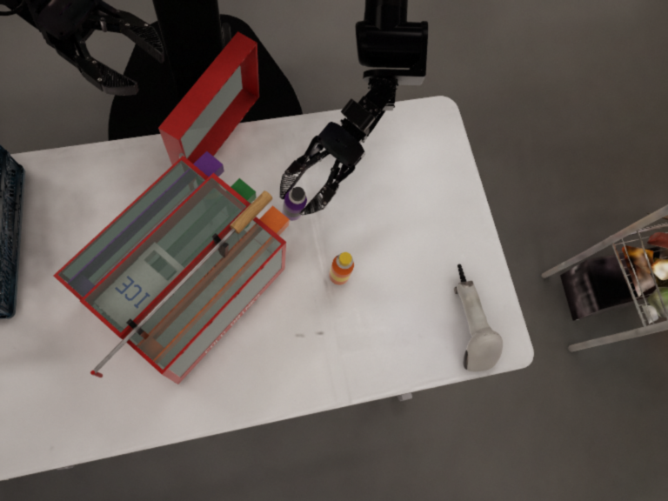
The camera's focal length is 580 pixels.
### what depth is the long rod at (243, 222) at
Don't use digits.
Thirty-six inches

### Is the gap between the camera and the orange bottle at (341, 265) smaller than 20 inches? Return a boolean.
False

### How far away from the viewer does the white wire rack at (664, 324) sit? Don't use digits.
Fifty-seven inches

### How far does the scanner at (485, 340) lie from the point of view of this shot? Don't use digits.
Forty-one inches

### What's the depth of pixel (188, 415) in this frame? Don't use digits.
Forty inches

